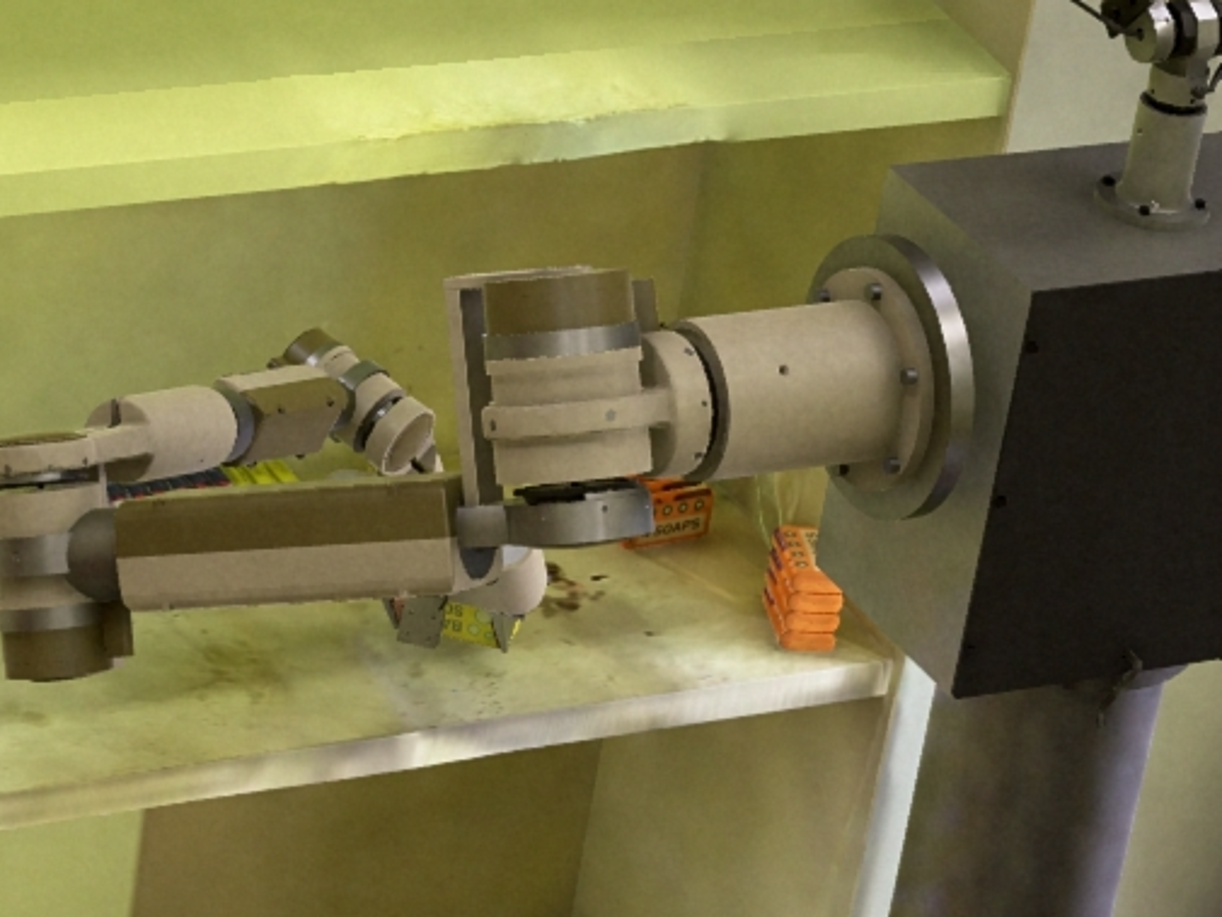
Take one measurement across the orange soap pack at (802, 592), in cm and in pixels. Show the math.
True size ≈ 9.0 cm
Edges: (802, 527), (802, 650)
Apparent size = 650 − 527 = 123 px
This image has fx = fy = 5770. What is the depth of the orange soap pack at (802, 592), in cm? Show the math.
Depth = focal length × true size / apparent size = 5770 × 9.0 / 123 = 422.2 cm
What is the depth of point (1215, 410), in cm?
336.3
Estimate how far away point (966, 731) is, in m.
3.50
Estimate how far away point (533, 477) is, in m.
3.22
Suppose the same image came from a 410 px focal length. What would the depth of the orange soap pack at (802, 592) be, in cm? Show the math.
Depth = focal length × true size / apparent size = 410 × 9.0 / 123 = 30.0 cm
